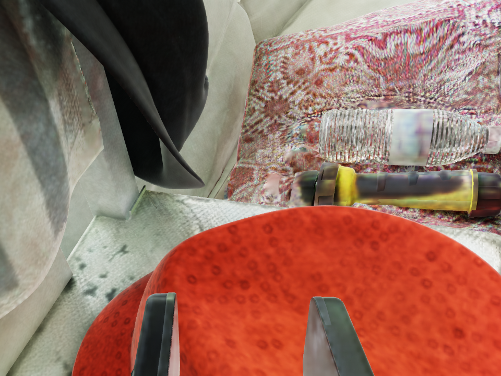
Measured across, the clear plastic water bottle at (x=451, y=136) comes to 6.5 centimetres.
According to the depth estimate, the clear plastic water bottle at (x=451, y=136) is 51.4 centimetres from the camera.
